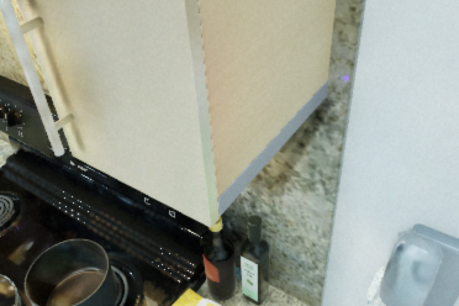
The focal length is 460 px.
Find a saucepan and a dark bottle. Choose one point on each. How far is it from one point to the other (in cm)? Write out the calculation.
Saucepan: pixel (80, 290), depth ≈ 106.3 cm
Dark bottle: pixel (217, 252), depth ≈ 99.2 cm
Gap across the image ≈ 33.4 cm
Depth gap = 106.3 - 99.2 = 7.1 cm
Total distance = √(gap across the image² + depth gap²) = √(33.4² + 7.1²) = 34.1 cm
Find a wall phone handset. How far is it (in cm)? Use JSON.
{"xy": [416, 280], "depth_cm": 72.8}
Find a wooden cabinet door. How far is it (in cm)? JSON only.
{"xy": [133, 11], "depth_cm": 38.9}
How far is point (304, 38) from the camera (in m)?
0.559
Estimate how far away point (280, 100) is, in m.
0.563
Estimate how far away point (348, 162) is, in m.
0.772
